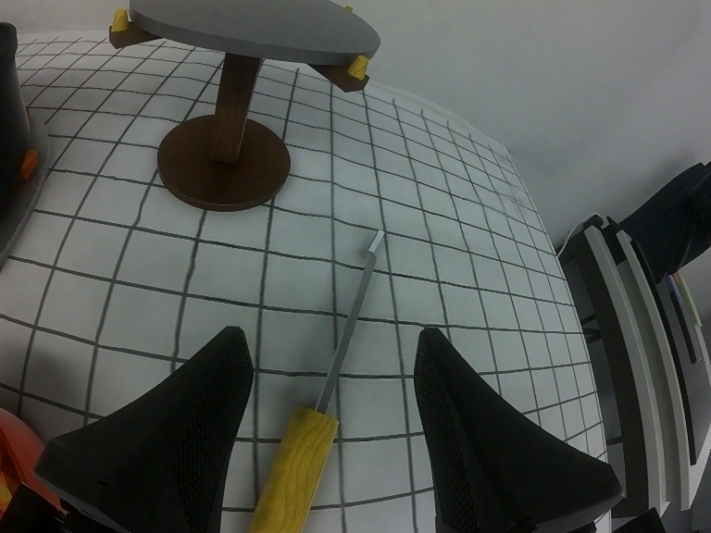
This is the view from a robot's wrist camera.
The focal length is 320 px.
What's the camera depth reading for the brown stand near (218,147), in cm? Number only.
20.6
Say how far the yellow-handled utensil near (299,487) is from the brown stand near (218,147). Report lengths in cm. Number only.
22.2
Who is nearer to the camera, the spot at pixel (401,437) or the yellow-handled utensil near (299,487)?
yellow-handled utensil near (299,487)
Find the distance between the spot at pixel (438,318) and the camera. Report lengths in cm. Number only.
23.9
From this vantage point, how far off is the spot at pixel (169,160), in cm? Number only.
19.8
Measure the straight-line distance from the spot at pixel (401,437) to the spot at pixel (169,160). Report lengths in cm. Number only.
25.2
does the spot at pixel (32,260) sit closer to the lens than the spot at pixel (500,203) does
Yep
